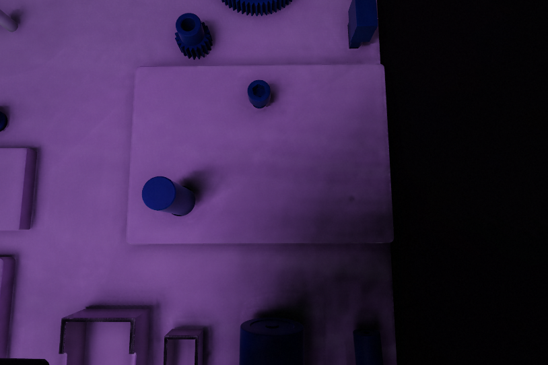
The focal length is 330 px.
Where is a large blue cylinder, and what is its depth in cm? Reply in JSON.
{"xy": [268, 363], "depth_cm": 15.4}
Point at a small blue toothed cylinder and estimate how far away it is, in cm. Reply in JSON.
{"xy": [190, 36], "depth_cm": 19.2}
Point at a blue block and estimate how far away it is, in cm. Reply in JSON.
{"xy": [365, 23], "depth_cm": 18.4}
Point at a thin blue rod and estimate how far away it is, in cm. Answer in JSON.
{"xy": [364, 364], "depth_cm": 17.2}
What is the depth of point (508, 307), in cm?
19.4
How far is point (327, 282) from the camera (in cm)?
19.1
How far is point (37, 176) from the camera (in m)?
0.202
